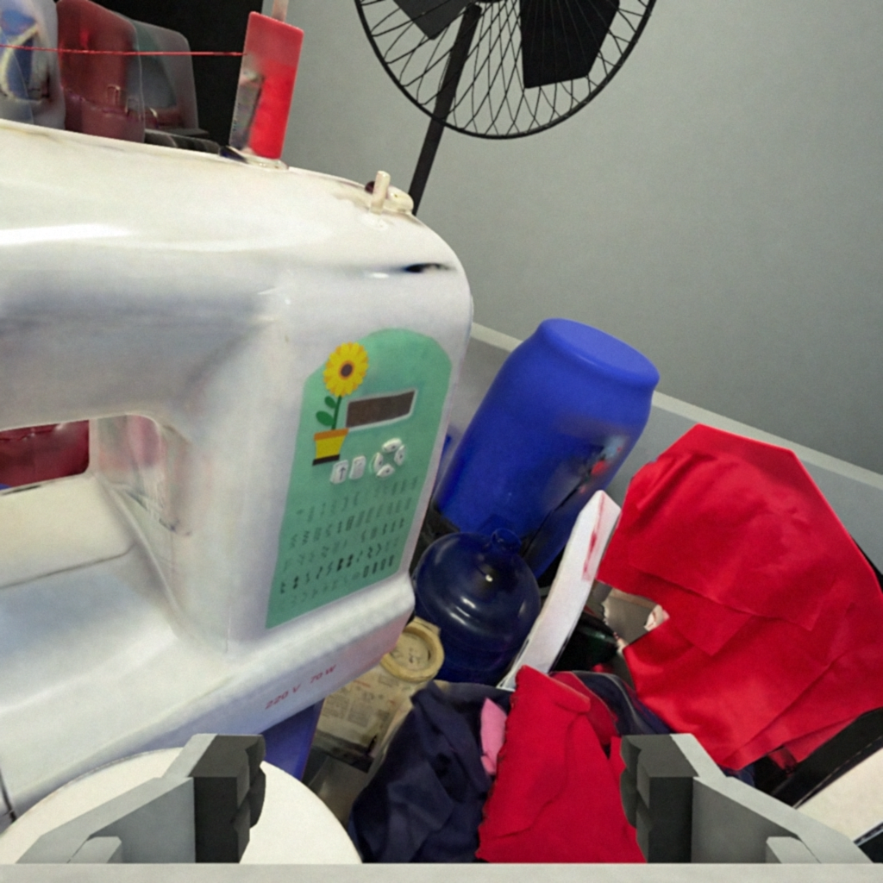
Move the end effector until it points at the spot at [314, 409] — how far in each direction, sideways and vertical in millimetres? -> Adjust 59 mm left and 78 mm up.
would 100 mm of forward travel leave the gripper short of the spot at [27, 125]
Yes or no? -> Yes
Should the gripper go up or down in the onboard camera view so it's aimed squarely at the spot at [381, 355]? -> Up, in the camera frame.
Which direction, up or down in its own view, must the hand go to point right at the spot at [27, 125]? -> Up from the camera's view.
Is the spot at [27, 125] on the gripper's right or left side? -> Hmm, left.
